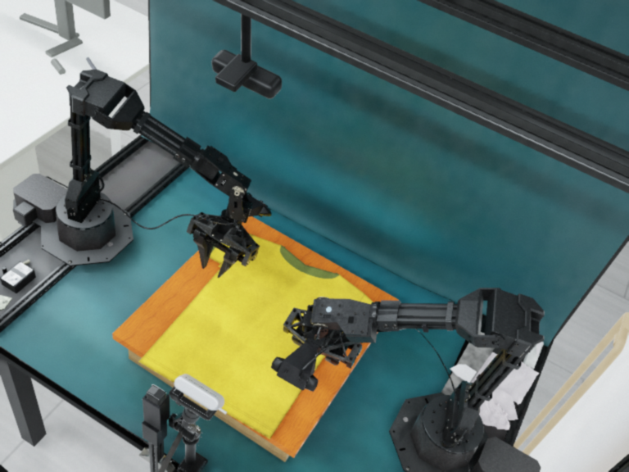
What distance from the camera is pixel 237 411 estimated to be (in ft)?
4.288

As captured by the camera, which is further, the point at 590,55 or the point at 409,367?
the point at 409,367

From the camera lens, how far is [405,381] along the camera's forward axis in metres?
1.537

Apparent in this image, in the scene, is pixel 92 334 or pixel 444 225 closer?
pixel 92 334

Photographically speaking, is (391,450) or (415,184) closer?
(391,450)

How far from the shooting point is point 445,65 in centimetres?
135.8

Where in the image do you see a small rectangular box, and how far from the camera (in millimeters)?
(20, 274), 1530 millimeters

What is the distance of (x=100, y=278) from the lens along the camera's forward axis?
159.0cm

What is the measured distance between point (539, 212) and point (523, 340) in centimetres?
48.1

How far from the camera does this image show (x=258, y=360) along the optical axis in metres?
1.389

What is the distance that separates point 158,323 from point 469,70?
0.803 m

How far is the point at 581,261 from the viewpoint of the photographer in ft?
4.855

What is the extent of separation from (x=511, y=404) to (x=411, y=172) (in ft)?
1.805

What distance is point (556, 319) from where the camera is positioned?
1610 millimetres

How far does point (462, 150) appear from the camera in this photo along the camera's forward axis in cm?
145.8

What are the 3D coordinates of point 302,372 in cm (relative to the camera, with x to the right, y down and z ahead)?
(-2.1, 24.2, 121.9)

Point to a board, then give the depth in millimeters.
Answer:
[161,304], 1446 millimeters

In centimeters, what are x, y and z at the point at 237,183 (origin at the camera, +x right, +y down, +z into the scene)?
(-15.1, -10.4, 135.2)

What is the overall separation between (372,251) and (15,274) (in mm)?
843
